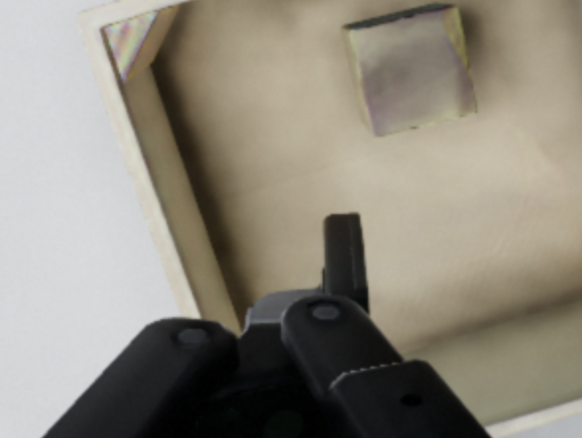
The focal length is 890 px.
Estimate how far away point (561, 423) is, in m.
0.299
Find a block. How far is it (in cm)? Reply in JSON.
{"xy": [422, 50], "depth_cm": 23.2}
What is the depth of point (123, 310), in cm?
28.0
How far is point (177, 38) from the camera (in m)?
0.254
